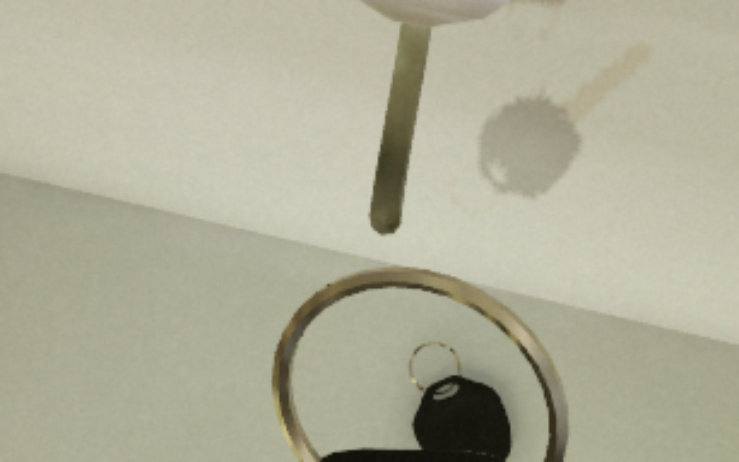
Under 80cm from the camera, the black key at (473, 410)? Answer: Yep.
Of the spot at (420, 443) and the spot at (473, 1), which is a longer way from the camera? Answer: The spot at (420, 443), it's more distant.
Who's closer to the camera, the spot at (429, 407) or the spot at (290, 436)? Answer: Closer: the spot at (290, 436)
